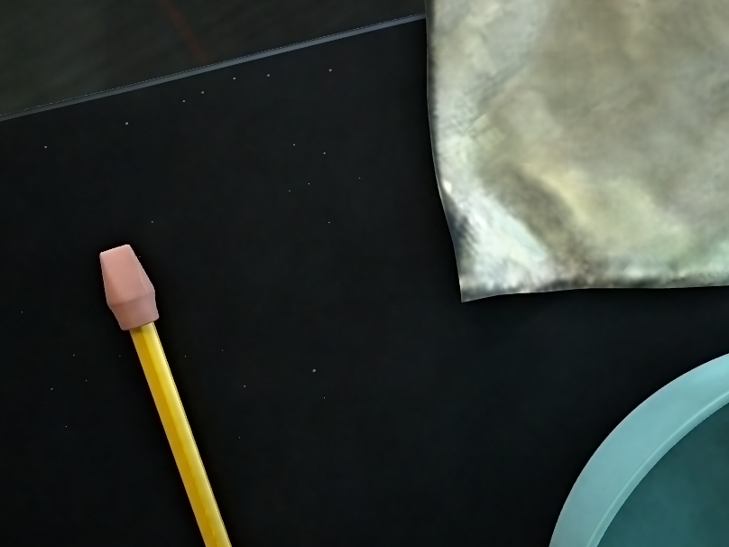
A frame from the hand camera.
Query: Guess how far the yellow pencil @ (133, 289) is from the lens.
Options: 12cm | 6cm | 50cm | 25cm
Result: 25cm
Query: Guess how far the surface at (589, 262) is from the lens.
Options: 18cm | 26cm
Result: 26cm
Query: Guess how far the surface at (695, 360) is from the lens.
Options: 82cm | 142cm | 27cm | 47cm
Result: 27cm
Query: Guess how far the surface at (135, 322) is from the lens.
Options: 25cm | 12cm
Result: 25cm
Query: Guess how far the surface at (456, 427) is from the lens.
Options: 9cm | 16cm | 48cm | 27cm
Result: 27cm
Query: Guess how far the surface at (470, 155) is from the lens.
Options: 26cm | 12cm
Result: 26cm
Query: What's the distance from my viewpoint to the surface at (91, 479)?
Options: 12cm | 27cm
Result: 27cm
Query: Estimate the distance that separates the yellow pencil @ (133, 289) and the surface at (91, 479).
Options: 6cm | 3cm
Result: 6cm
